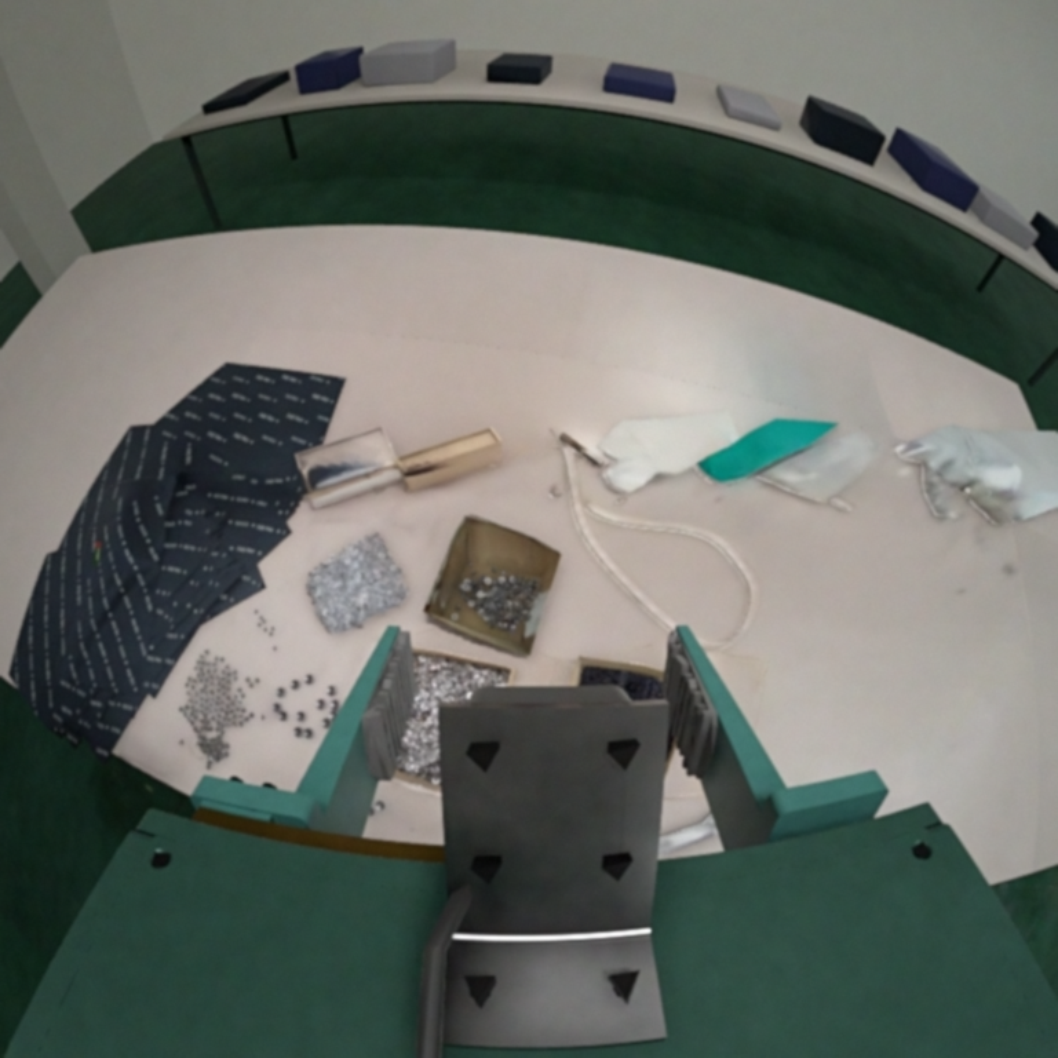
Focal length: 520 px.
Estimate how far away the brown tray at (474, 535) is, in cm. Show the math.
Real size ≈ 14.4 cm
Opposite edges: (475, 636), (514, 529)
Apparent size = √((514 - 475)² + (636 - 529)²) = 114 px
Distance from the camera = focal length · real size / apparent size = 520 · 14.4 / 114 = 65.7 cm
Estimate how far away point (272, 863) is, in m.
0.063
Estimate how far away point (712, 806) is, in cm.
11.1
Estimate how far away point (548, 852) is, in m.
0.055
